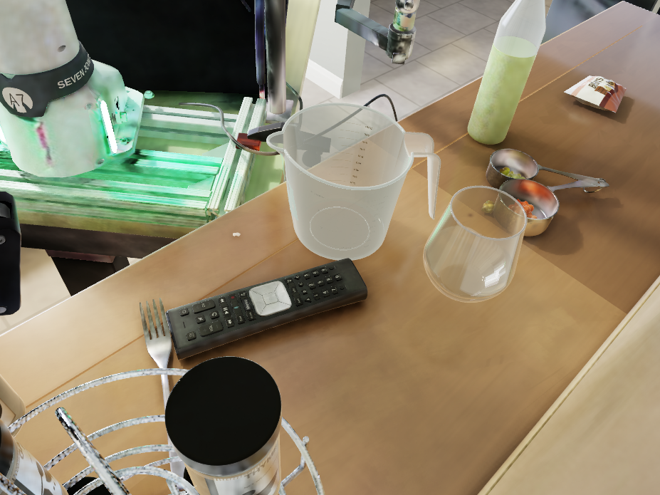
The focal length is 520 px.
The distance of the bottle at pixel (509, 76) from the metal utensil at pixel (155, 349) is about 52.1 cm.
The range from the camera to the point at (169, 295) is 52.0 cm.
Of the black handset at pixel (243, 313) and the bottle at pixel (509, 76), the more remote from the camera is the bottle.
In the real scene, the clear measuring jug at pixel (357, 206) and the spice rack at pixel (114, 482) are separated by 35.7 cm, point to point.
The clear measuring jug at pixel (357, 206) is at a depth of 48.4 cm.
